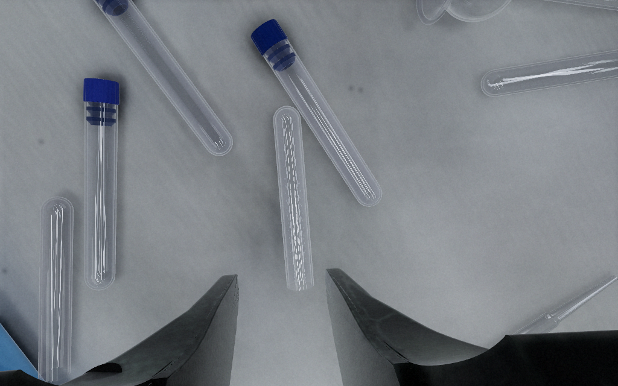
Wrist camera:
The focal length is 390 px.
Prompt: Camera distance of the test tube at 506,79?
Response: 6.4 inches

Prompt: distance from camera to the clear tube at 105,236?
Response: 6.3 inches

Prompt: After going 2 inches forward, am I still short of the surface at 85,12? True or false?
Response: True

Prompt: If I'm looking through this camera, how far away is the surface at 26,251?
Response: 6.7 inches

Prompt: Measured only along the gripper's pointing direction, how far away from the fingertips is the surface at 528,10?
Response: 3.5 inches

